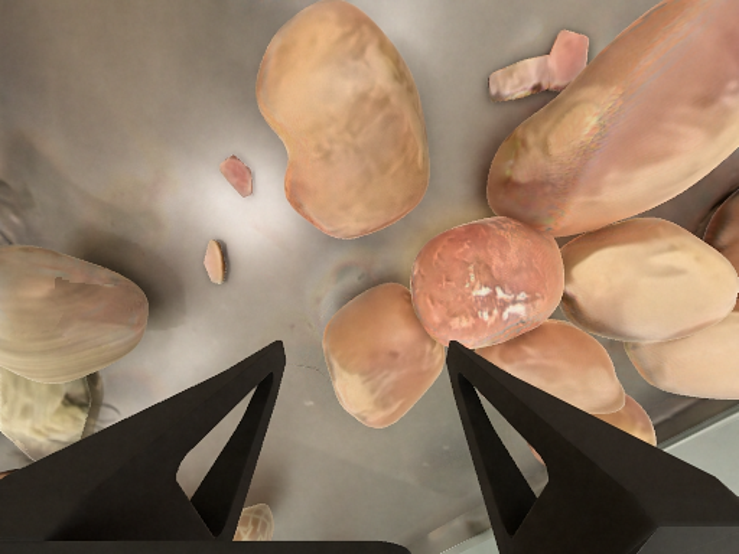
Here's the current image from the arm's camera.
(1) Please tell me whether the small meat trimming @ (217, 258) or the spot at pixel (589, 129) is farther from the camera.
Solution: the small meat trimming @ (217, 258)
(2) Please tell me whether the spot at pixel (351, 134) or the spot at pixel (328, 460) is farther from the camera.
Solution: the spot at pixel (328, 460)
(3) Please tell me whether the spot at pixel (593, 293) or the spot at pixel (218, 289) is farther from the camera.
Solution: the spot at pixel (218, 289)
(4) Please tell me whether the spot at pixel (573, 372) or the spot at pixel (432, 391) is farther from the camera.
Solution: the spot at pixel (432, 391)
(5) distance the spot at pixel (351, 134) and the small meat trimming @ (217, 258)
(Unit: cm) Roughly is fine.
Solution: 22 cm
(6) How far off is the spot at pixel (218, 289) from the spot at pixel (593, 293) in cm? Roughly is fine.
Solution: 42 cm
